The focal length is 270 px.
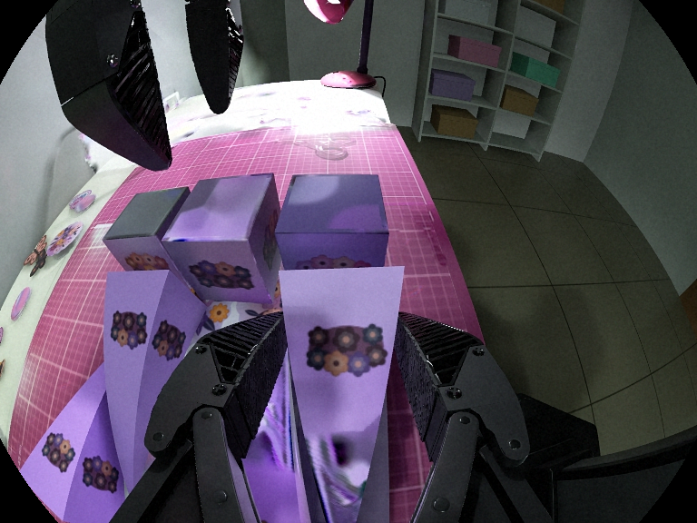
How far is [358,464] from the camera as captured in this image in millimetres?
91

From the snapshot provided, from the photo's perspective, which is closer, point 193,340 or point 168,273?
point 168,273

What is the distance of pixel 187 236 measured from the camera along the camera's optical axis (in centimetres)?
13.6

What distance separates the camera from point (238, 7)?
0.10m

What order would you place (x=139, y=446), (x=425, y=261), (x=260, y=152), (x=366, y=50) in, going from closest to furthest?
(x=139, y=446), (x=425, y=261), (x=260, y=152), (x=366, y=50)

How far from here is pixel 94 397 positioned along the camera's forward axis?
0.326 feet

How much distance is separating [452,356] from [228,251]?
12.3 centimetres

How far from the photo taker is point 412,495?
105 millimetres

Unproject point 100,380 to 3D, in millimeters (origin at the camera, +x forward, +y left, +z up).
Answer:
(111, 164, -79)

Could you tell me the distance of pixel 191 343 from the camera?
15.9cm

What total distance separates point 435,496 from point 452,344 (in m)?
0.06

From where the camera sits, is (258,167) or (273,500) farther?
(258,167)

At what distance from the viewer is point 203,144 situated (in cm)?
36.9

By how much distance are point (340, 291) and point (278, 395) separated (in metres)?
0.07

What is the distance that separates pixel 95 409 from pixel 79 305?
150mm

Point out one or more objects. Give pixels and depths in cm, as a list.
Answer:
- paper cube [215, 233]: 13.7 cm
- pink desk lamp [364, 79]: 56.1 cm
- paper pyramid [338, 318]: 11.1 cm

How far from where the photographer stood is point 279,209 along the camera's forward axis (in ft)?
0.64

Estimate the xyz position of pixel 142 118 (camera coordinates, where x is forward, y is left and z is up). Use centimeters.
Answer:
(6.4, 7.0, 4.9)
